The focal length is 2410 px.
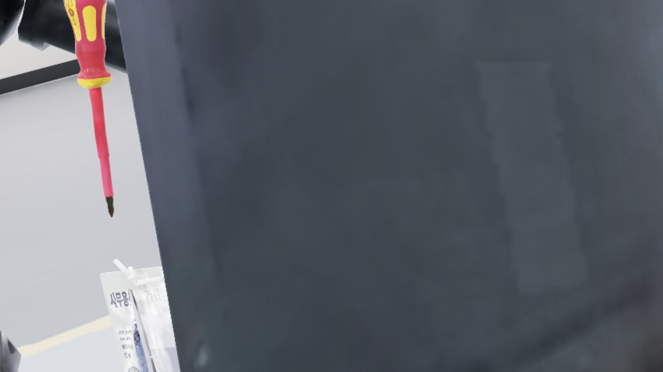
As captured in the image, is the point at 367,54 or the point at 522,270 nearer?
the point at 367,54

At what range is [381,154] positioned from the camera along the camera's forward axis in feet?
6.120

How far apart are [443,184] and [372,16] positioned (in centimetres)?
15.7

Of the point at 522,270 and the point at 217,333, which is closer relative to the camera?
the point at 217,333

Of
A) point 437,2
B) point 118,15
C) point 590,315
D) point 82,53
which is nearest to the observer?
point 118,15

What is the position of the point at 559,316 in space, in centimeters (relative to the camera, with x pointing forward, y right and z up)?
(205.4, 19.5, -11.1)

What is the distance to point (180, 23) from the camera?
5.555 feet

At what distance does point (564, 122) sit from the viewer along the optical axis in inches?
81.44

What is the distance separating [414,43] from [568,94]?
0.734ft

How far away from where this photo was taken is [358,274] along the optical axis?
1841mm

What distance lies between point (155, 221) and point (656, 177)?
0.665m

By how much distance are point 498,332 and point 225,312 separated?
336 mm

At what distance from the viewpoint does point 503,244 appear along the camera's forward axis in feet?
6.530

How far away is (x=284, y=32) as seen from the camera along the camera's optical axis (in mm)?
1779

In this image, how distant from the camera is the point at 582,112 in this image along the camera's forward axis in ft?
6.860

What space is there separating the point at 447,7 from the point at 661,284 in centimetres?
40.3

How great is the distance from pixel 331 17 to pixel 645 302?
503 mm

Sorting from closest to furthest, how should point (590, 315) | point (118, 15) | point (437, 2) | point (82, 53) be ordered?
point (118, 15) < point (82, 53) < point (437, 2) < point (590, 315)

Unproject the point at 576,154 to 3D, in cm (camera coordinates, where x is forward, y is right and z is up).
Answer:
(208.2, 21.2, 2.7)

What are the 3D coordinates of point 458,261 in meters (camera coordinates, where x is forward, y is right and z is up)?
(1.940, 0.102, -0.061)

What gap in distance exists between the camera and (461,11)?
1953 millimetres

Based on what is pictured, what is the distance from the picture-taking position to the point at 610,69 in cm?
213.0

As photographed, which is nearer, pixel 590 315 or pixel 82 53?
pixel 82 53
